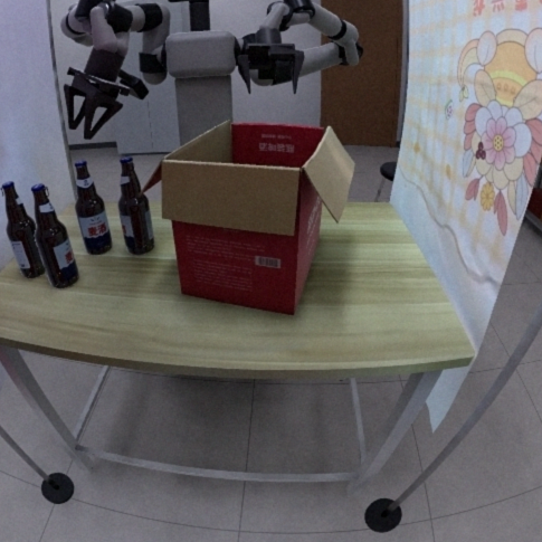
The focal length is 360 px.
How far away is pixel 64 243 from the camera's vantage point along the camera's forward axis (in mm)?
617

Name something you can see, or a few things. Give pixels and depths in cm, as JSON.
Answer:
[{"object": "brown beer bottle", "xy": [130, 202], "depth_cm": 70.1}, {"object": "cardboard bottle crate", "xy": [250, 264], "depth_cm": 58.5}]

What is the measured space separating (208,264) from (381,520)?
974mm

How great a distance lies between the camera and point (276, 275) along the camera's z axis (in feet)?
1.92

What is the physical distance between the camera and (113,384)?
1.31 meters

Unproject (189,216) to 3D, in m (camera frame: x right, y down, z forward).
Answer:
(-0.123, -0.082, 0.523)

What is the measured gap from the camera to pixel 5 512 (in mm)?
774

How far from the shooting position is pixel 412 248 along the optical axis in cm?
81.4

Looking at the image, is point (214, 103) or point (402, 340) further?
point (214, 103)

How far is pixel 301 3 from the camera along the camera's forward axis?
0.62 meters

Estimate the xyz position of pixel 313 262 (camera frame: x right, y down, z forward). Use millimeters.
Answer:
(91, -18, 768)

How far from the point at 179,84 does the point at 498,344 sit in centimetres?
176.3

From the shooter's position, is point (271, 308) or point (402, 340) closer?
point (402, 340)

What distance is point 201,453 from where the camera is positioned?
1.11m

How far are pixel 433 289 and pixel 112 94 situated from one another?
0.70 meters

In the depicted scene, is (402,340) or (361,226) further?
(361,226)

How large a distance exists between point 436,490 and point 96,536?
3.550ft

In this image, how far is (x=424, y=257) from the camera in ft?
2.57
